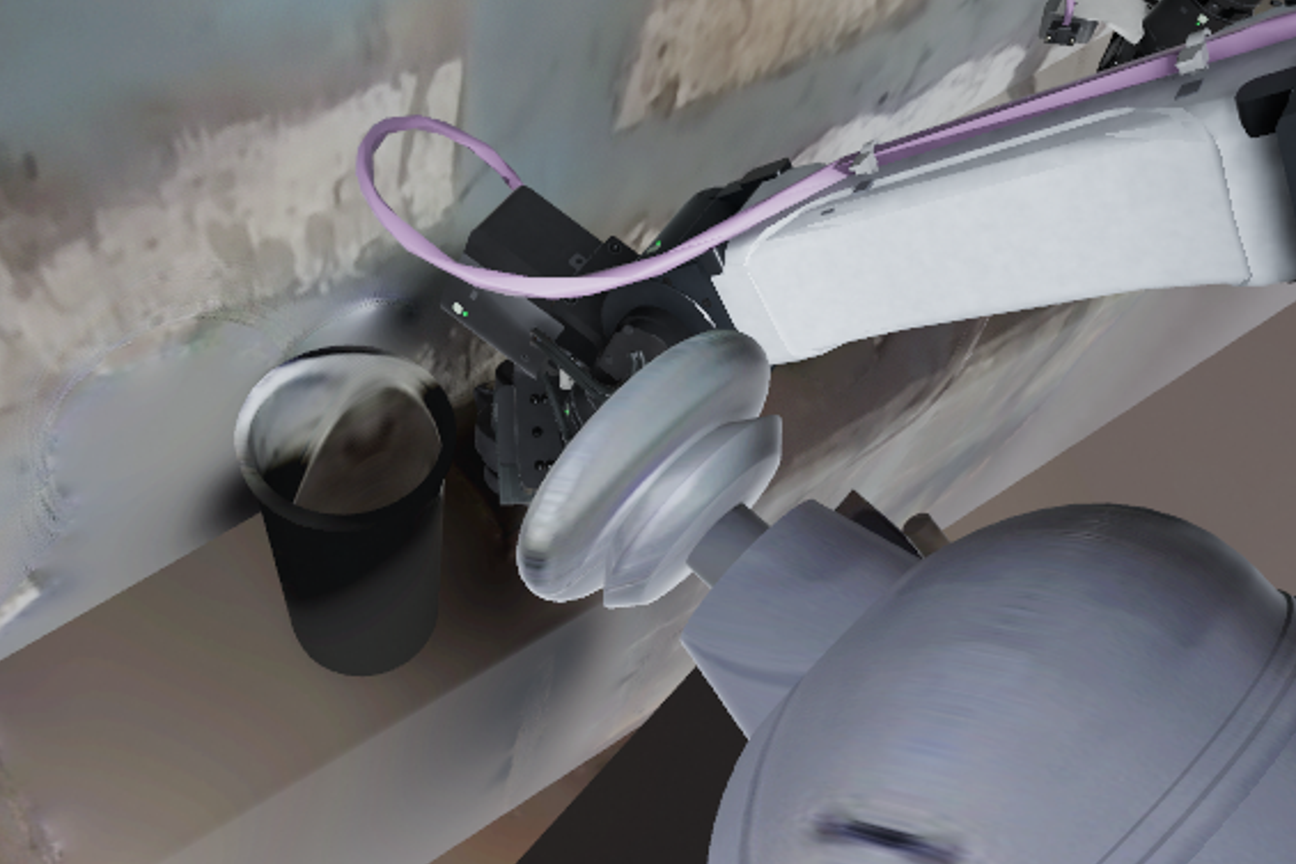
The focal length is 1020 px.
The black open cylinder at pixel (340, 567): how wide (millimetres)? Number only.
97
